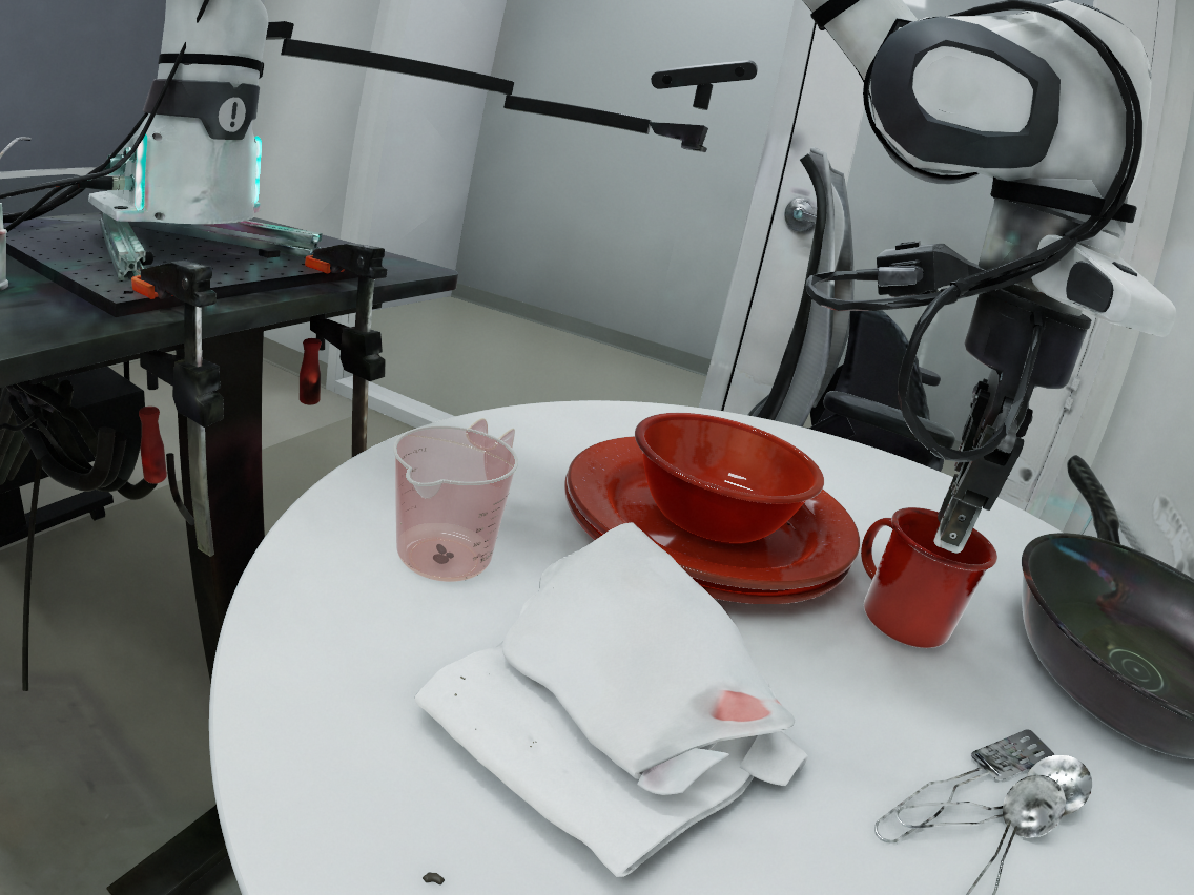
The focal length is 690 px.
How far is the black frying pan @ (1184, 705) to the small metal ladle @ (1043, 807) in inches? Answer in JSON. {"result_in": 10.7}
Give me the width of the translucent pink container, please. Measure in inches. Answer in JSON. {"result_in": 2.9}
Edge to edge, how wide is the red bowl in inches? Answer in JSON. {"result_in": 5.2}
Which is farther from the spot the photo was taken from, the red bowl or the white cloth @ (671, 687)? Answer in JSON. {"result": "red bowl"}
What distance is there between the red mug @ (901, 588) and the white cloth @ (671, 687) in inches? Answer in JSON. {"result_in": 9.4}
